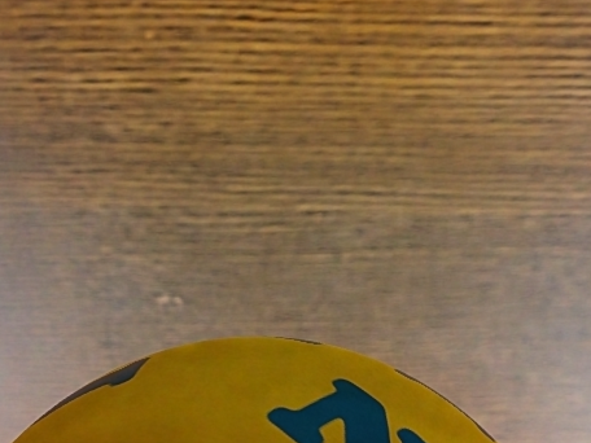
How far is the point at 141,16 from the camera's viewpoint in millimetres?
188

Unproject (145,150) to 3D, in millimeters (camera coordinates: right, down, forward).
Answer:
(-35, -16, 200)

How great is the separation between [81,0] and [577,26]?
109 millimetres

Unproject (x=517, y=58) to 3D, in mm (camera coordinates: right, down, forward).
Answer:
(49, -36, 191)

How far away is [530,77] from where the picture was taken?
0.632 ft

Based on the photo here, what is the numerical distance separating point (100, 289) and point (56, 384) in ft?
0.101

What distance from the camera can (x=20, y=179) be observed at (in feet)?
0.665

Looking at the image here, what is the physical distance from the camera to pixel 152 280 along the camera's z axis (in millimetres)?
212

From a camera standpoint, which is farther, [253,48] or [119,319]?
[119,319]

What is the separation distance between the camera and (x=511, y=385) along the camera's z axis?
222 millimetres

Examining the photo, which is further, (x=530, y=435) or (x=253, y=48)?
(x=530, y=435)

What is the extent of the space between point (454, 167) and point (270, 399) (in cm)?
13.8

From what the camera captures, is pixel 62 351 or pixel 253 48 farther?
pixel 62 351

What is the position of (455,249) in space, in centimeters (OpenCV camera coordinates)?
(3.9, 0.7, 20.8)

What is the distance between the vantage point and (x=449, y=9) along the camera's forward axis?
187mm

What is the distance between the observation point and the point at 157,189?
0.203 m

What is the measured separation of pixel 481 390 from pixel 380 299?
37 millimetres

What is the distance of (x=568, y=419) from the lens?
226 millimetres

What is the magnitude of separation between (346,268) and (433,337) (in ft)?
0.096

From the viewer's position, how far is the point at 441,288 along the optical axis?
0.696 ft

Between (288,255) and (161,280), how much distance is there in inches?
1.27
